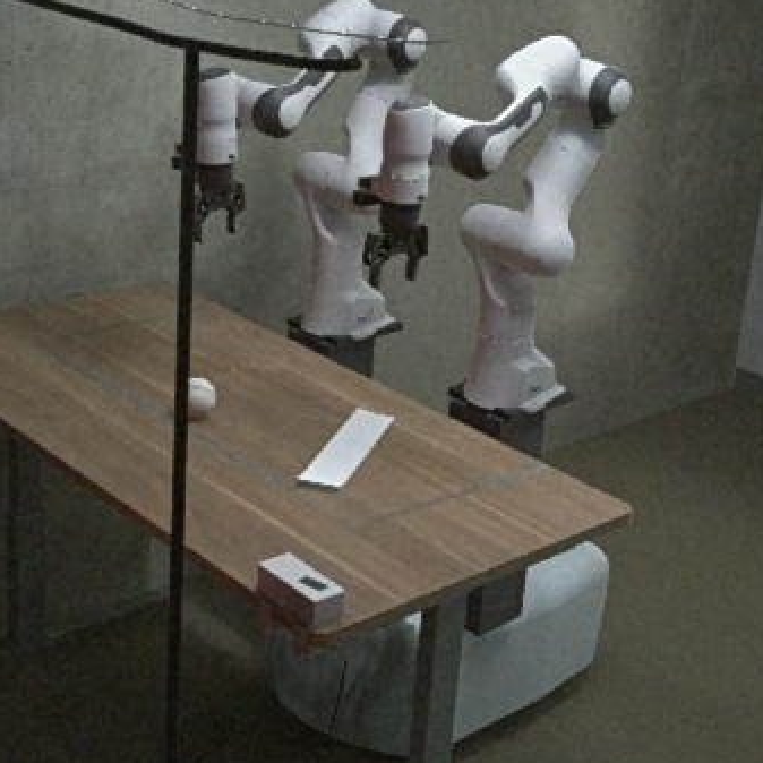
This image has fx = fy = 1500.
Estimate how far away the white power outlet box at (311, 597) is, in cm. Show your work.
Real size ≈ 14.9 cm
Endpoints: (260, 563), (341, 617)
Size in the image = √((341 − 260)² + (617 − 563)²) = 97 px
Distance = focal length × real size ÷ size in the image = 1500 × 14.9 ÷ 97 = 230.4 cm
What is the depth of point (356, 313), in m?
3.331
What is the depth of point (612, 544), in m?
4.368
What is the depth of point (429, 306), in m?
4.340
